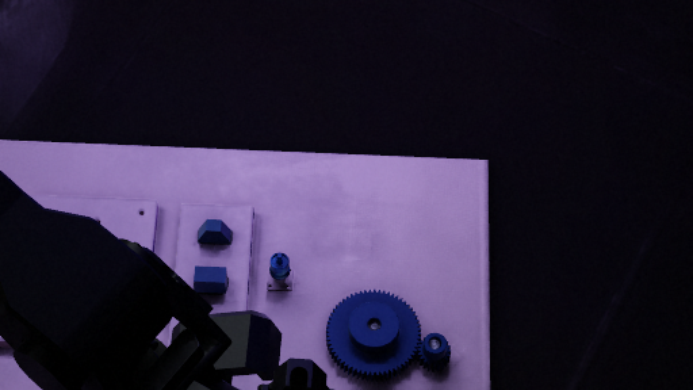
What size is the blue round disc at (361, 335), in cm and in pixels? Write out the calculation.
Physical size ~ 6.2 cm
Endpoints: (326, 335), (420, 335)
Size in pixels = 420 - 326 = 94 px
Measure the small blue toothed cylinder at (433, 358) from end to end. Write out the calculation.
Physical size ~ 2.6 cm
Endpoints: (433, 333), (433, 372)
Size in pixels = 372 - 333 = 39 px
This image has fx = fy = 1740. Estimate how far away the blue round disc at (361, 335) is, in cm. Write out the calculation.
Depth = focal length * physical size / size in pixels = 1740 * 6.2 / 94 = 114.8 cm
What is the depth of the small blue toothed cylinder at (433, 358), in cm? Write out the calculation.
Depth = focal length * physical size / size in pixels = 1740 * 2.6 / 39 = 116.0 cm
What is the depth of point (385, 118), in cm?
124.1
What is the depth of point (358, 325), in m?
1.126
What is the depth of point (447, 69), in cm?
126.4
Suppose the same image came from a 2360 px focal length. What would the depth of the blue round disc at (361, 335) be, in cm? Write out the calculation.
Depth = focal length * physical size / size in pixels = 2360 * 6.2 / 94 = 155.7 cm
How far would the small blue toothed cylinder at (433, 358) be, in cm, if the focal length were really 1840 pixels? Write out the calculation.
Depth = focal length * physical size / size in pixels = 1840 * 2.6 / 39 = 122.7 cm
